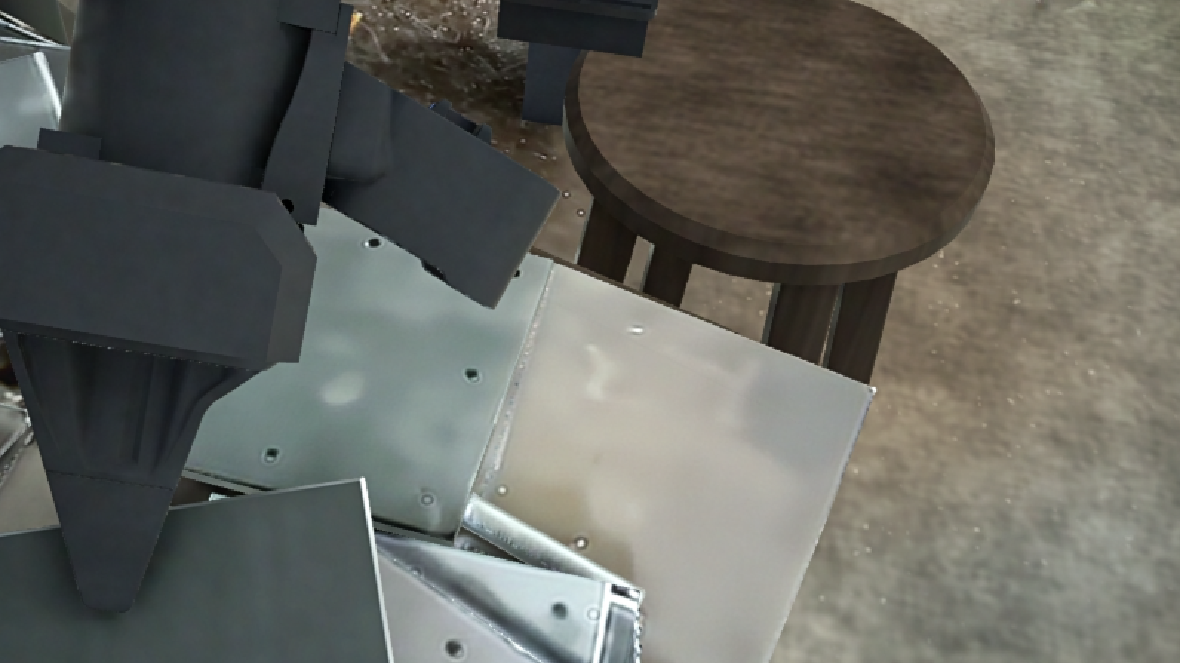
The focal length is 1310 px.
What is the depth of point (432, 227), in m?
0.285
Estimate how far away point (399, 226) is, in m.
0.285
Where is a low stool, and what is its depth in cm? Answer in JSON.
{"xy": [847, 160], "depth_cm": 79.2}
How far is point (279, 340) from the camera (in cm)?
21.7
